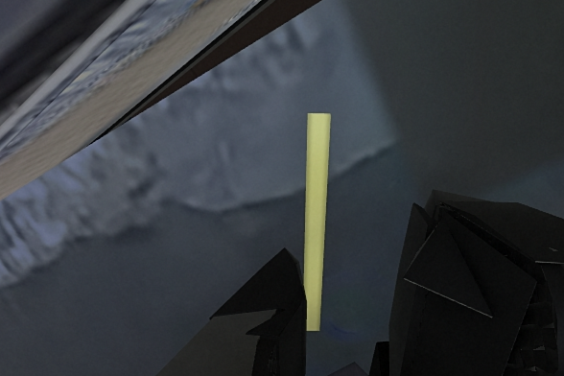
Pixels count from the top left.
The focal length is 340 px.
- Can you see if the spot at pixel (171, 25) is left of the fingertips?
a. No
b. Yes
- b
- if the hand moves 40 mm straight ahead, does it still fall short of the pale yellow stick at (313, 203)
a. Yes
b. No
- b
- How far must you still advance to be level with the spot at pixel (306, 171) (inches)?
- 0.6 in
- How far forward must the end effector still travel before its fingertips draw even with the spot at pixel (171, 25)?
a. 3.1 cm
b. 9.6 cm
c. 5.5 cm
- c
